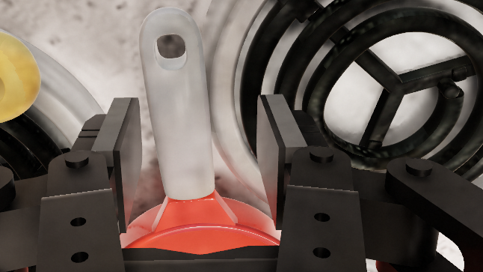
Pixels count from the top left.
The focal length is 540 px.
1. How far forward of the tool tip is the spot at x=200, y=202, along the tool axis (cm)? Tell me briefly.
1.8 cm more.
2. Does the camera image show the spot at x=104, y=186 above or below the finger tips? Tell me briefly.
The spot at x=104, y=186 appears below the finger tips in the camera image.
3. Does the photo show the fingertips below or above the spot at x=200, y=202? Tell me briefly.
The fingertips appear above the spot at x=200, y=202 in the photo.
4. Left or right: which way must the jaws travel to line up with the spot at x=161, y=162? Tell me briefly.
Left, I think.
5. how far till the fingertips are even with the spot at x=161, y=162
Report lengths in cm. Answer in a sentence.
I'd say 1.4 cm.
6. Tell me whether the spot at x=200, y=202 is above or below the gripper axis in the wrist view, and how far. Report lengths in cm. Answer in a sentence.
Moving 3.4 cm down aligns it.
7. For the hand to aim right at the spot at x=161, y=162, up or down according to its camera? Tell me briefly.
Down, toward the spot at x=161, y=162.
